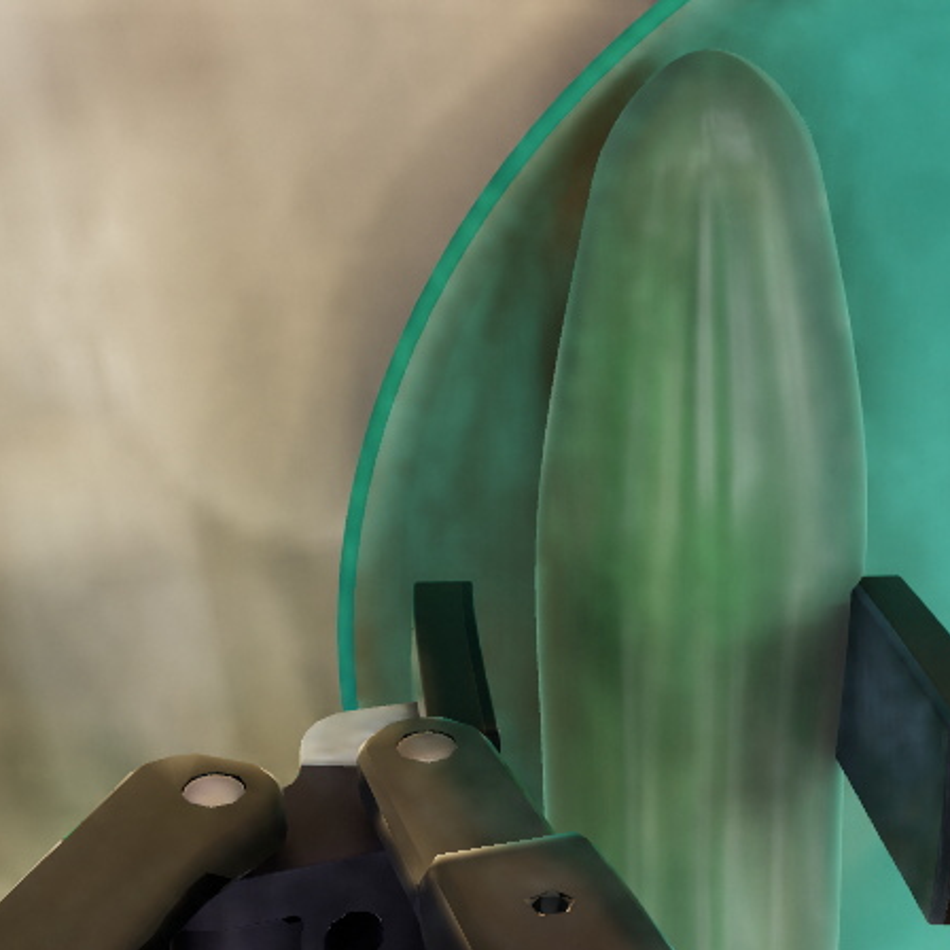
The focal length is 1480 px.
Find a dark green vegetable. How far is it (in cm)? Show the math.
Location: (692, 431)
Opposite edges: (538, 509), (867, 519)
Size in the image = sqrt((867 - 538)**2 + (519 - 509)**2) = 329 px
True size ~ 3.5 cm
Distance = focal length * true size / size in the image = 1480 * 3.5 / 329 = 15.7 cm
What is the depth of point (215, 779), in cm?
12.2
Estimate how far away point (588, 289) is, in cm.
15.8
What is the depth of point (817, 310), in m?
0.152
